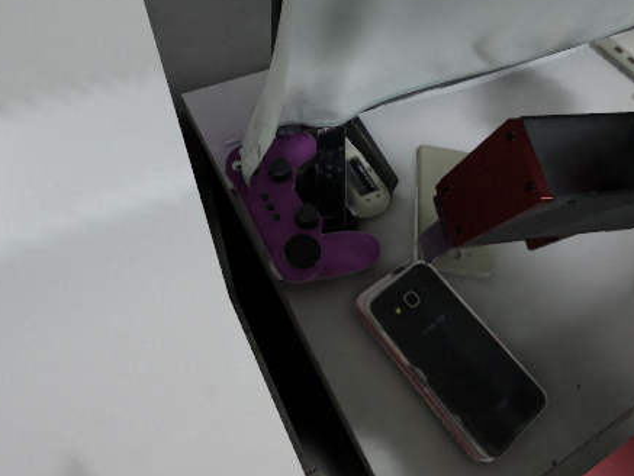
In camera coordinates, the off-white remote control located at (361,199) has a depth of 39 centimeters.
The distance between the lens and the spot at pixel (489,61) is 43 centimeters.
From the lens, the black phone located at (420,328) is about 32 centimeters away.
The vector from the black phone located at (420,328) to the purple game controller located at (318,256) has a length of 10 centimeters.
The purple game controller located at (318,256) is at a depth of 33 centimeters.
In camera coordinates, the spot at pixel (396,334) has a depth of 32 centimeters.
